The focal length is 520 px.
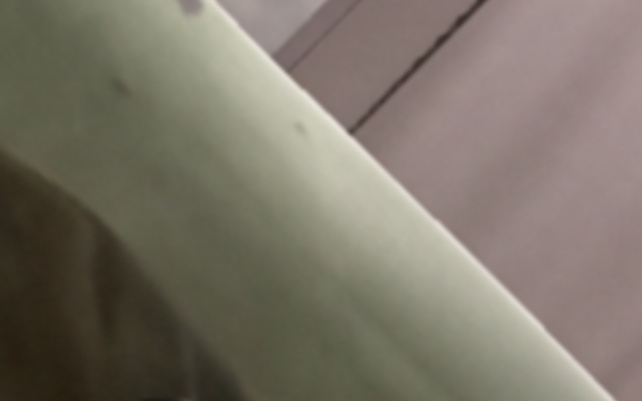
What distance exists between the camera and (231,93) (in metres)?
0.103

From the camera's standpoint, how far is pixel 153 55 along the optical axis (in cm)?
9.7

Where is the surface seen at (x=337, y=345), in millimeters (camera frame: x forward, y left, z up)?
(97, -3, -27)

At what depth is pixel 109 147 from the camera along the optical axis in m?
0.091

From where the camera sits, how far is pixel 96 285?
0.083 metres

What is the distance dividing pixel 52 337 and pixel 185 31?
0.062 m

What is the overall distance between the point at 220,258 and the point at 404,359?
0.127ft

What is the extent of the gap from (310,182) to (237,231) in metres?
0.017

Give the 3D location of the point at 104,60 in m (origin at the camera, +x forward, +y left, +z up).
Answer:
(0.094, 0.039, 0.025)

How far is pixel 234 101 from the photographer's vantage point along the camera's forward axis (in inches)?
4.02

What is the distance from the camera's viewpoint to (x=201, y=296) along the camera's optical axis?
90mm

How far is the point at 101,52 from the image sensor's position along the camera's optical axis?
9.4 centimetres

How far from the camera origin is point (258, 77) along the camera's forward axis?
0.109 m

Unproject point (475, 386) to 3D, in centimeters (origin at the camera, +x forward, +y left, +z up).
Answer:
(10.5, -2.8, -3.5)

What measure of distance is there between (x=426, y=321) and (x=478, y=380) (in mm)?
15

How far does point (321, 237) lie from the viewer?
0.330 feet
